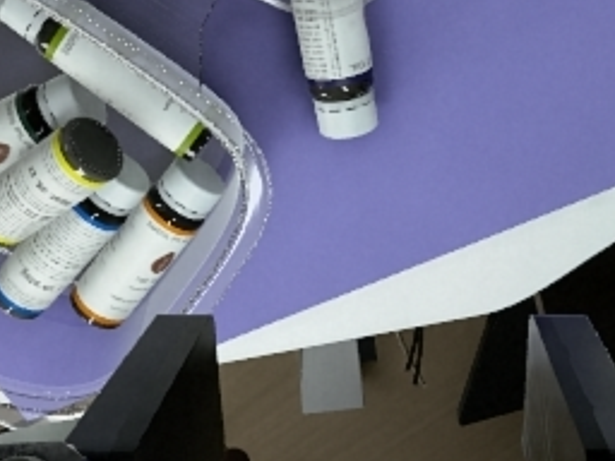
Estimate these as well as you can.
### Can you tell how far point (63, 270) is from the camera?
33.9 centimetres.

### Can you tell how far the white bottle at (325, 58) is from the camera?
29.3 centimetres.

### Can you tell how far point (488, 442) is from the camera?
131.0 centimetres.

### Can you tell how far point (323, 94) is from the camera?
29.9 centimetres.

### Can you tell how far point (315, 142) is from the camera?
33.1 centimetres.

